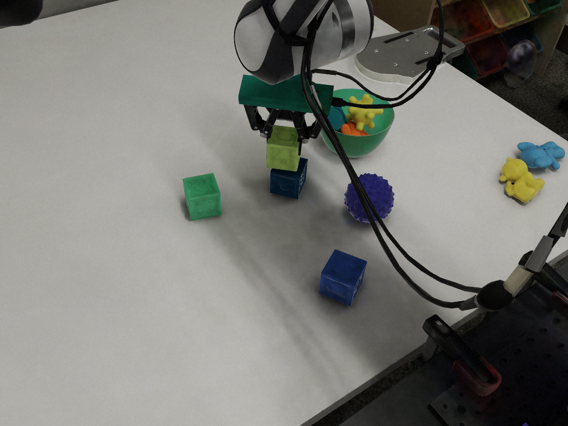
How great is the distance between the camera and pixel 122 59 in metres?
1.305

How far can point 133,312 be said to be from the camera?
832mm

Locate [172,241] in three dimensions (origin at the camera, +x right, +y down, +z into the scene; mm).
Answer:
(-187, 48, 929)

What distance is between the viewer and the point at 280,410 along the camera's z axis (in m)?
0.736

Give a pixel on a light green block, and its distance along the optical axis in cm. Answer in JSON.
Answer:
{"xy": [285, 136], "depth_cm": 94.4}

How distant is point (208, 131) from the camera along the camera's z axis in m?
1.131

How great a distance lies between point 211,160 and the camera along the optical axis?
1071 millimetres

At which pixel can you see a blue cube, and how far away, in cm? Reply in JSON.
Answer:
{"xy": [343, 270], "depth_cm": 83.5}

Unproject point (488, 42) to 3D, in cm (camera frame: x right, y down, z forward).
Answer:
(87.0, -72.2, 236.2)

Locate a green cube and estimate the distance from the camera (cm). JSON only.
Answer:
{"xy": [204, 185], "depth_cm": 94.7}

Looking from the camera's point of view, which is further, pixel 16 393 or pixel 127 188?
pixel 127 188

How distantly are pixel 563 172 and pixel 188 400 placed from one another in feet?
2.690

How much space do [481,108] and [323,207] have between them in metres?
0.475

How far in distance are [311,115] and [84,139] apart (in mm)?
465

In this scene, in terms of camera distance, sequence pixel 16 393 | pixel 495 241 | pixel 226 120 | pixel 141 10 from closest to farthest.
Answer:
pixel 16 393, pixel 495 241, pixel 226 120, pixel 141 10

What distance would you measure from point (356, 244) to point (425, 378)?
31.4 centimetres

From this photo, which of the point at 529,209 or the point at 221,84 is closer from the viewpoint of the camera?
the point at 529,209

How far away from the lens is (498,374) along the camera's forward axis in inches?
24.74

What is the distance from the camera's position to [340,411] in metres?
1.392

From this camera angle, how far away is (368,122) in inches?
42.69
